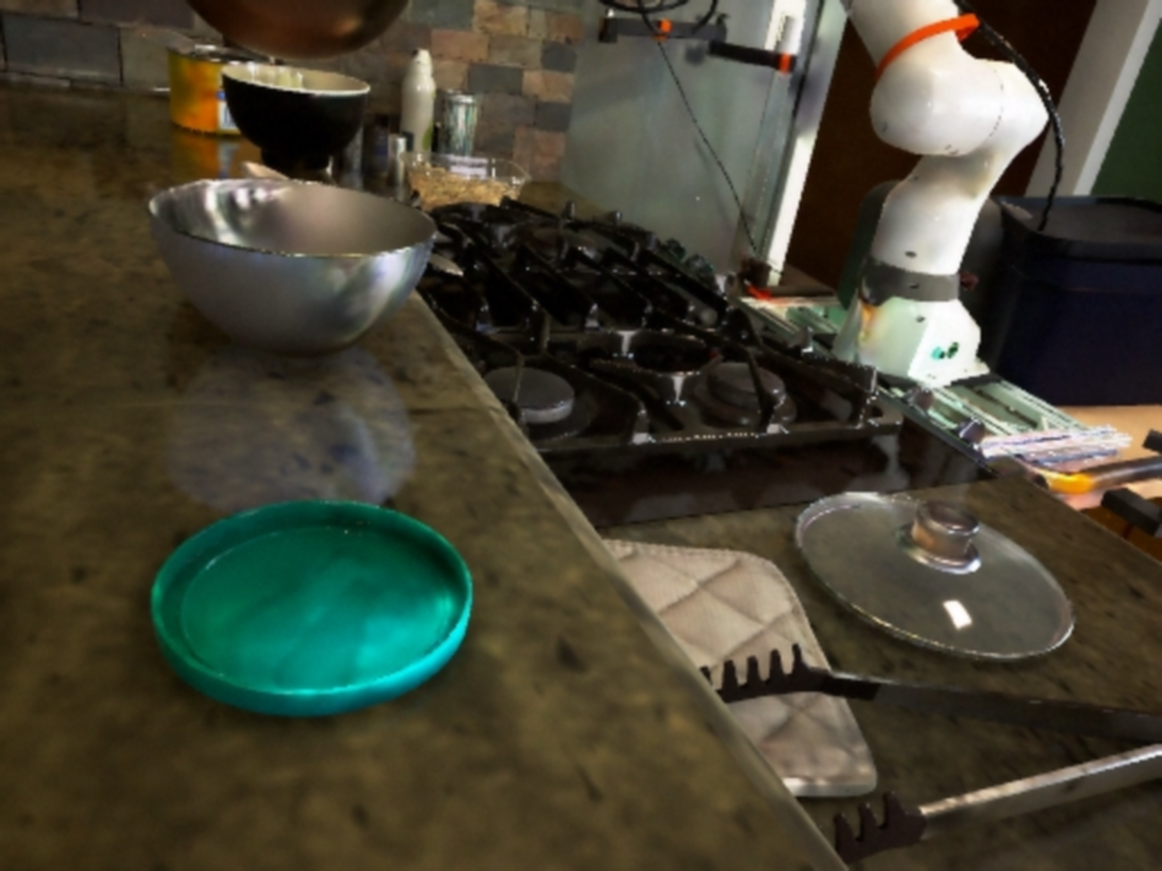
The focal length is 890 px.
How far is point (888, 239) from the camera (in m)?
1.126
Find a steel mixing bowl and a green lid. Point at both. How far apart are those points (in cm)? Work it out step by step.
Steel mixing bowl: at (248, 241), depth ≈ 43.9 cm
Green lid: at (314, 565), depth ≈ 27.5 cm
Gap in the image plane ≈ 16.0 cm
Depth gap = 43.9 − 27.5 = 16.4 cm
Distance = √(gap in the image plane² + depth gap²) = √(16.0² + 16.4²) = 22.9 cm
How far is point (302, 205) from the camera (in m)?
0.450
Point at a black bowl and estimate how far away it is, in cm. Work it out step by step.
Pixel: (293, 125)
Opposite edges: (229, 110), (360, 126)
Span in the image = √((360 − 229)² + (126 − 110)²) = 132 px
Actual span ≈ 9.7 cm
Distance from the camera = focal length × actual span ÷ span in the image = 890 × 9.7 ÷ 132 = 65.4 cm
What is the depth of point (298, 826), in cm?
19.7
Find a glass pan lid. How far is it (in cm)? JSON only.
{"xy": [958, 584], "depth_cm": 58.9}
